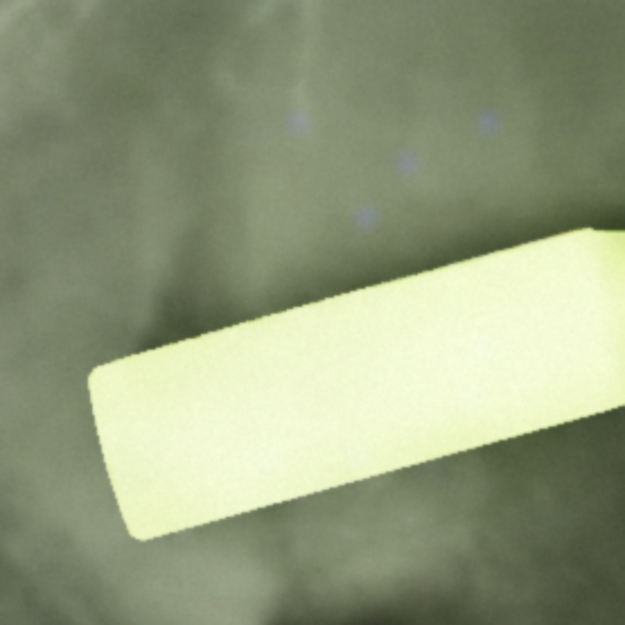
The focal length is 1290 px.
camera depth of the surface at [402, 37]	23.5 cm
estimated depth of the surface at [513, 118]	23.4 cm
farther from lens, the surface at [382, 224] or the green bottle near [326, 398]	the surface at [382, 224]
